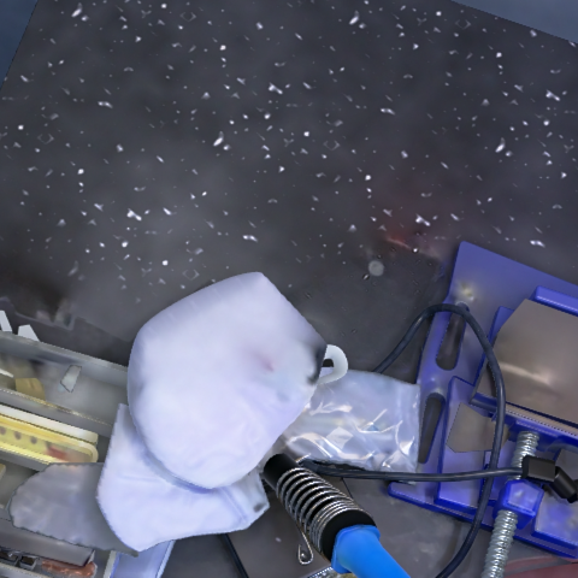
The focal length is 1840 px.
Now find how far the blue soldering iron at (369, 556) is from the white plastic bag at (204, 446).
134 millimeters

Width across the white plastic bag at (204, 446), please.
100 millimeters

